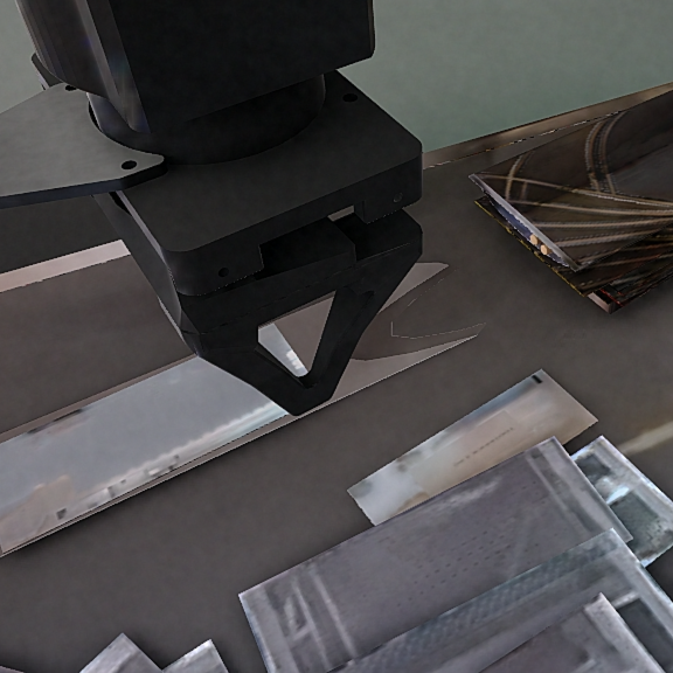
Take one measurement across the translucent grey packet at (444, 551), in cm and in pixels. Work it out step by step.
True size ~ 12.4 cm
Edges: (253, 634), (594, 487)
Apparent size = sqrt((594 - 253)**2 + (634 - 487)**2) = 371 px
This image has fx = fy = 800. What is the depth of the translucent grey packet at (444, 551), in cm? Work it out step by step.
Depth = focal length * true size / apparent size = 800 * 12.4 / 371 = 26.7 cm
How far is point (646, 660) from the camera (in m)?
0.235
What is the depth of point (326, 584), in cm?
26.1
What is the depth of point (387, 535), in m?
0.272
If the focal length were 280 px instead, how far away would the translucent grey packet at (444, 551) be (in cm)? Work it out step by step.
Depth = focal length * true size / apparent size = 280 * 12.4 / 371 = 9.4 cm
